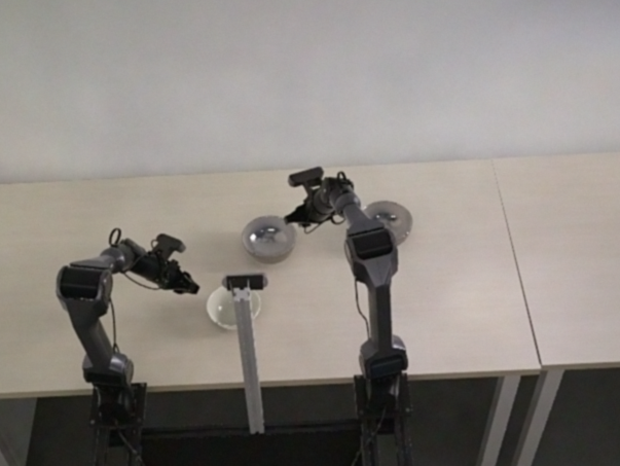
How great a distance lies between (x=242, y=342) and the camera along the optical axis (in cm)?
182.5

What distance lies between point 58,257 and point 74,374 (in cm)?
37.9

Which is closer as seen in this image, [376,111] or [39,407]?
[376,111]

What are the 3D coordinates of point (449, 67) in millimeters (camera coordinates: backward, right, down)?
(-2410, 359, -425)

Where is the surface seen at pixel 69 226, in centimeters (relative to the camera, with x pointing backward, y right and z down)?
(-251.5, -65.0, -1.7)

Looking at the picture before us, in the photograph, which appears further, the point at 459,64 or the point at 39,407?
the point at 39,407

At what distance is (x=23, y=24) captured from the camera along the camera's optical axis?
223.8 centimetres

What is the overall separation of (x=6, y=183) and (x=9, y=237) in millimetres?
208

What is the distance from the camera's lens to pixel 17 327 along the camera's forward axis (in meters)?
2.295

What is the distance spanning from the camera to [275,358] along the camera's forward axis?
222.3 centimetres

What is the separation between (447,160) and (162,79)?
0.835 metres

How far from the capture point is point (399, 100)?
2483mm

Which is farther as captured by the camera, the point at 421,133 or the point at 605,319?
the point at 421,133

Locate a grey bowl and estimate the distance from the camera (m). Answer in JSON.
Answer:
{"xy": [265, 235], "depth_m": 2.452}

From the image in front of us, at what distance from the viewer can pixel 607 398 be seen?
299.7cm

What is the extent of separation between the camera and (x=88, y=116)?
8.082 ft

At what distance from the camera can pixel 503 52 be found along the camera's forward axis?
238.6 cm

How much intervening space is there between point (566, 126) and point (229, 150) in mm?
931
